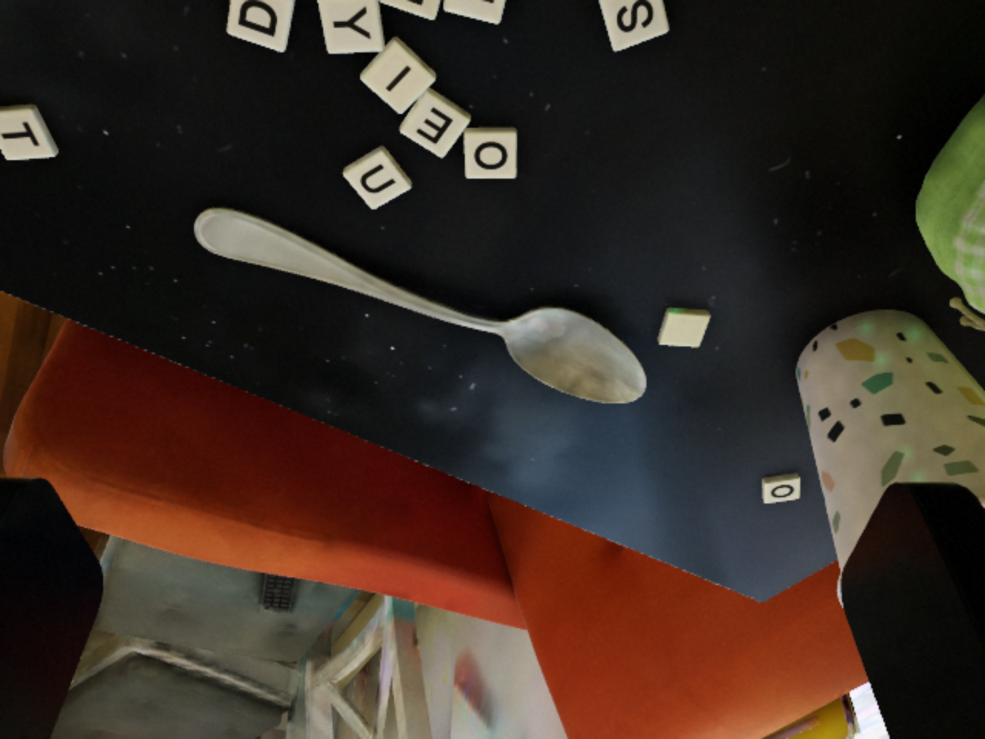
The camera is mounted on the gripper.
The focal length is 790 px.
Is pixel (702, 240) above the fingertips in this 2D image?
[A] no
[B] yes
B

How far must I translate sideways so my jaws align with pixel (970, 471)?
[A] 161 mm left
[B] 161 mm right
B

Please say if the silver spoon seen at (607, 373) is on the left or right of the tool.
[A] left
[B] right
B

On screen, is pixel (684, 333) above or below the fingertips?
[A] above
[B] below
A

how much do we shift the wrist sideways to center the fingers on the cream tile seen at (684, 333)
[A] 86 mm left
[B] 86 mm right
B

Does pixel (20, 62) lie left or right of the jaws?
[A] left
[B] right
A

